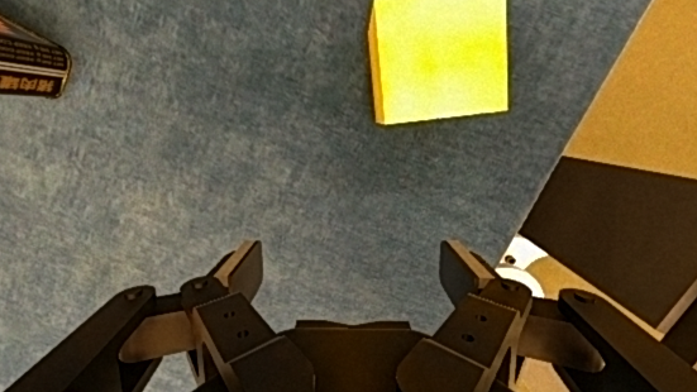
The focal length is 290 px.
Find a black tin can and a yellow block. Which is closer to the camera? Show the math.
Black tin can: at (37, 67), depth ≈ 22.6 cm
Yellow block: at (438, 41), depth ≈ 16.3 cm
Depths: 16.3 < 22.6
Answer: yellow block
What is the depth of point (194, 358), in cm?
9.2
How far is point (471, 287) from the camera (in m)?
0.10
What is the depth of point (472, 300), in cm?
7.8
